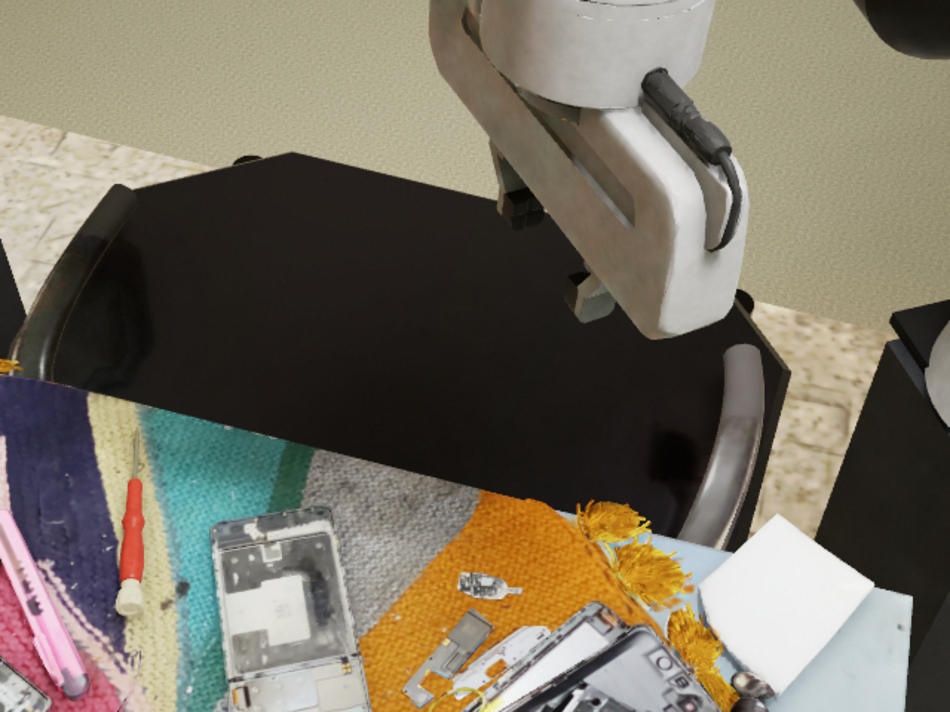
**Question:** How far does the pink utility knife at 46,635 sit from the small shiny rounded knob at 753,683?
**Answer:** ~392 mm

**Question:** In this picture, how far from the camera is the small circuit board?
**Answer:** ~807 mm

